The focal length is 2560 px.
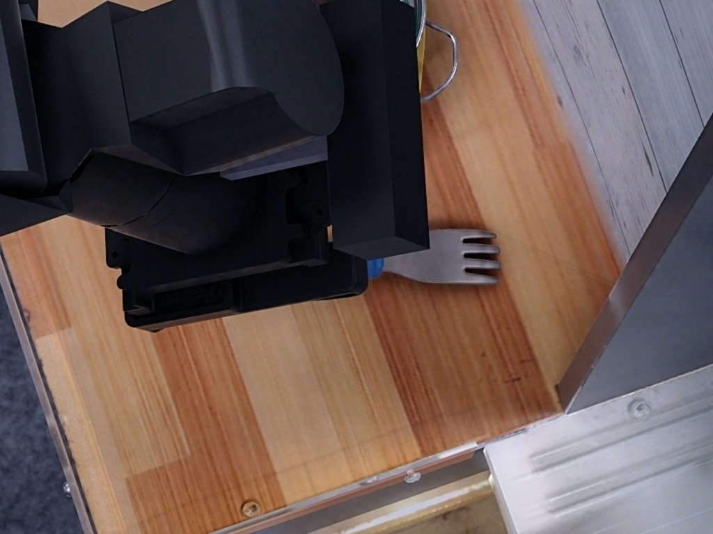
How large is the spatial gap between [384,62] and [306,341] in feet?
0.747

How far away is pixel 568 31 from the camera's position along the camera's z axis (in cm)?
108.0

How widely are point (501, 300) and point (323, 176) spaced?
18.1 cm

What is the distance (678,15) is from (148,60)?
7.60 inches

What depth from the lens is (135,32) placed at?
837mm

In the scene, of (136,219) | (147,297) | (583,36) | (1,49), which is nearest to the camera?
(1,49)

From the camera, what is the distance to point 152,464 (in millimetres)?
1082

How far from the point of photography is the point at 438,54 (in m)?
1.127

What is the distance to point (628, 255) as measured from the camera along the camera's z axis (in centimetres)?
110.1

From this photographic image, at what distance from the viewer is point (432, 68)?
1126mm

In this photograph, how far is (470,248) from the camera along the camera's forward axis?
1.101 meters

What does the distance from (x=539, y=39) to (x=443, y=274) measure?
11.8 cm

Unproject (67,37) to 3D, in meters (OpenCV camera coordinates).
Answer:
(-0.096, -0.076, 0.848)

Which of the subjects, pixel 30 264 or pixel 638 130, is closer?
pixel 638 130

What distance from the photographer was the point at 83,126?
84.4 cm

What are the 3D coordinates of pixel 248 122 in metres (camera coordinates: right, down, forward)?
(-0.036, -0.048, 0.843)

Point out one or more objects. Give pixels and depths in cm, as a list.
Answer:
- silver metal pot (421, 12): 109.0 cm
